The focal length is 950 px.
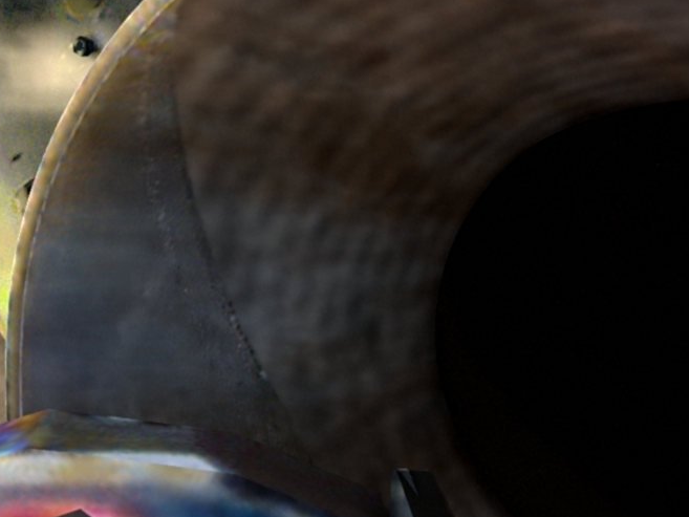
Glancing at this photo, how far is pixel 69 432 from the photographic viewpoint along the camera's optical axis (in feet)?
0.49

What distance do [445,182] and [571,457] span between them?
137 millimetres

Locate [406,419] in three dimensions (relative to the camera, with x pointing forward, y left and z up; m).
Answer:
(0.447, -0.028, -0.074)

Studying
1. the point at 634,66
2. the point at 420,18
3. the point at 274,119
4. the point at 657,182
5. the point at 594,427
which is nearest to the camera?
the point at 420,18

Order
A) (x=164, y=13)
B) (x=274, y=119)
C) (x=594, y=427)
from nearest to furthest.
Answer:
(x=164, y=13)
(x=274, y=119)
(x=594, y=427)

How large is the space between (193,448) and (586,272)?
0.30m

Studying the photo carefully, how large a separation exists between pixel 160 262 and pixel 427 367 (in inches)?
6.98

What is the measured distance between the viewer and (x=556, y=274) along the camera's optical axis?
16.97 inches

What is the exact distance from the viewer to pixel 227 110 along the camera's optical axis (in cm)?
30.6

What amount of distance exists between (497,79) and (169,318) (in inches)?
5.79

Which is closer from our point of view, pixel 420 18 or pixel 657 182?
pixel 420 18

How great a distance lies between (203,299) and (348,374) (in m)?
0.10

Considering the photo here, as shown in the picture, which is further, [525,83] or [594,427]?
[594,427]

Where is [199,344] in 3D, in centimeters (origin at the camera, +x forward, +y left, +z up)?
(35.4, 5.4, -3.2)

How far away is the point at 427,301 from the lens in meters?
0.46

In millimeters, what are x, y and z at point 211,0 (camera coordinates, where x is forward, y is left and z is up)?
(257, 37, 71)

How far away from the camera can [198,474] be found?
0.476 ft

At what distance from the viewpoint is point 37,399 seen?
0.30 meters

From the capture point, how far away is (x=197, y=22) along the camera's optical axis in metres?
0.27

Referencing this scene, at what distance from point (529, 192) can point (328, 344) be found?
4.40 inches

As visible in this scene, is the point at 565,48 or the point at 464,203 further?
the point at 464,203

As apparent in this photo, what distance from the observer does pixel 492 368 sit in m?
0.45

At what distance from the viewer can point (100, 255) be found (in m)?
0.31
